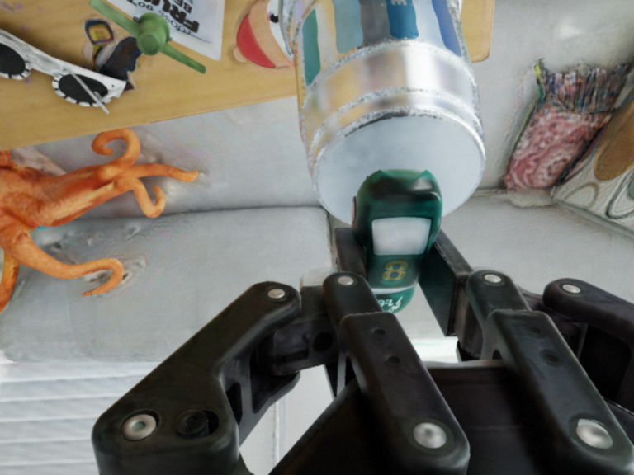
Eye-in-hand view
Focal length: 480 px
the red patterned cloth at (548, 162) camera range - 119.2cm
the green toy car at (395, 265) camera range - 15.4cm
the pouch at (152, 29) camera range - 25.6cm
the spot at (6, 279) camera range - 118.8cm
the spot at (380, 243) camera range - 14.9cm
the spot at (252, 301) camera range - 11.6cm
